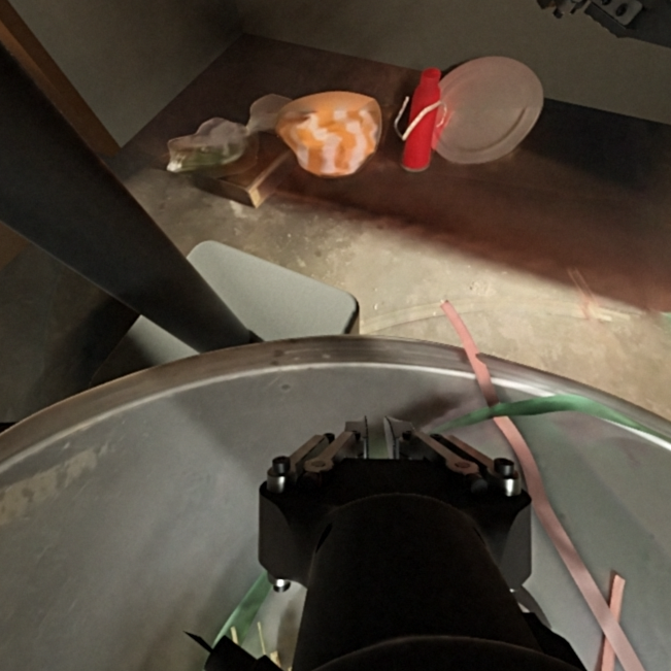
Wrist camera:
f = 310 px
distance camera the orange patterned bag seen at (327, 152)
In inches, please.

52.0 inches

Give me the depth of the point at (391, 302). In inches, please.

46.6 inches

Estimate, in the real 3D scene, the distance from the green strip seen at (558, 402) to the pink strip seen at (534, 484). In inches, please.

2.5 inches

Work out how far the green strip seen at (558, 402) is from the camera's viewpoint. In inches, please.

9.3 inches

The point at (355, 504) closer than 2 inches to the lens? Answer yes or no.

no

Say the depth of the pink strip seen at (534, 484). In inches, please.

9.1 inches

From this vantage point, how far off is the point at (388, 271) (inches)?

48.5 inches

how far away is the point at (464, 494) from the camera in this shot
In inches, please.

4.2 inches

